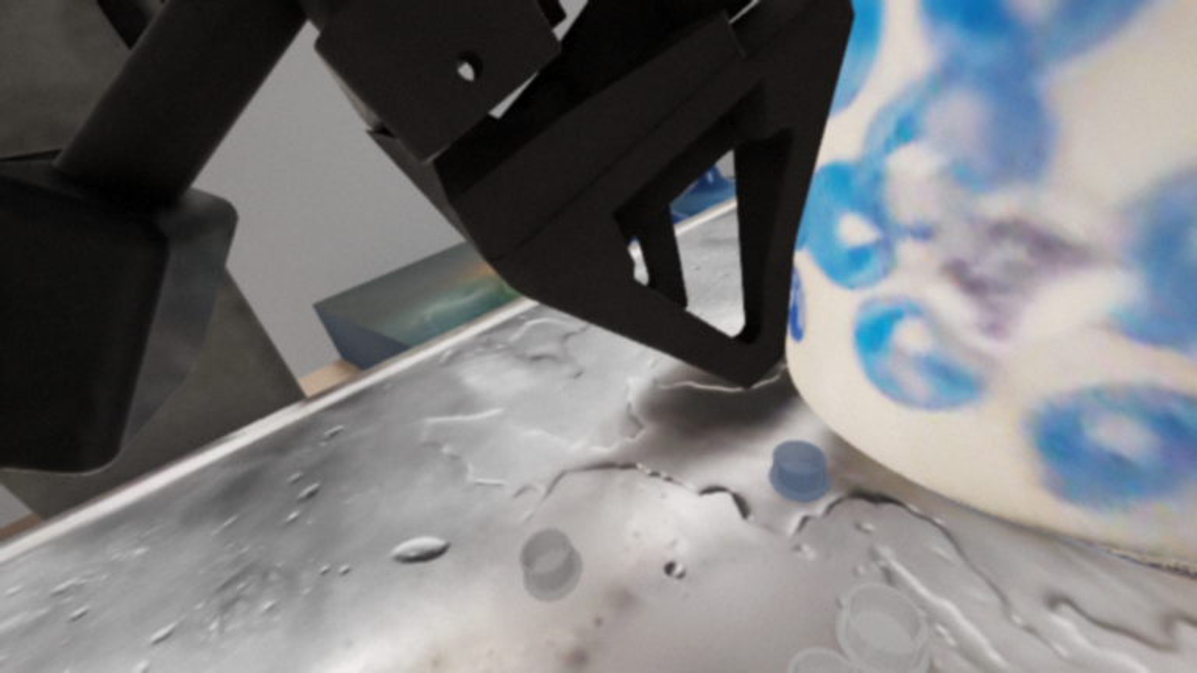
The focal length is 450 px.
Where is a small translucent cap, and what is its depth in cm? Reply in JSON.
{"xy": [884, 642], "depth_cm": 12.7}
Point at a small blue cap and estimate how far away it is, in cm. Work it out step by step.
Pixel: (809, 466)
Edge pixels: (799, 441), (799, 501)
Size in the image = 501 - 441 = 60 px
Actual size ~ 2.4 cm
Depth = focal length * actual size / size in the image = 450 * 2.4 / 60 = 18.0 cm
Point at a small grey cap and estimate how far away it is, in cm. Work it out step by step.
Pixel: (541, 577)
Edge pixels: (523, 577), (576, 551)
Size in the image = sqrt((576 - 523)**2 + (577 - 551)**2) = 59 px
Actual size ~ 2.1 cm
Depth = focal length * actual size / size in the image = 450 * 2.1 / 59 = 16.0 cm
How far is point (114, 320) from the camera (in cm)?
6.2
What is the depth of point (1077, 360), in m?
0.115
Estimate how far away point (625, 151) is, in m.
0.060
